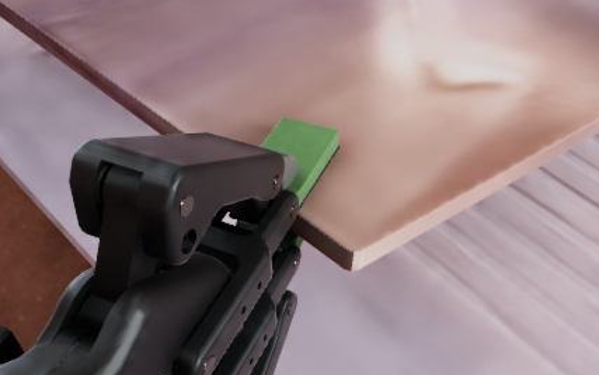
The distance between the lens and point (560, 139) is 0.234m.
In the comparison between point (56, 172) and point (100, 31), the closer to the camera is point (100, 31).
Point (56, 84) lies at roughly 0.406m from the camera.
Judging by eye, point (373, 110) is 0.244m from the camera.
Relative to the camera, point (17, 368) sits at a depth of 0.128m.
Measured in 3D, the distance from point (560, 139) to point (448, 349) is 0.119m.
Point (448, 349) appears at a camera distance of 0.296m.
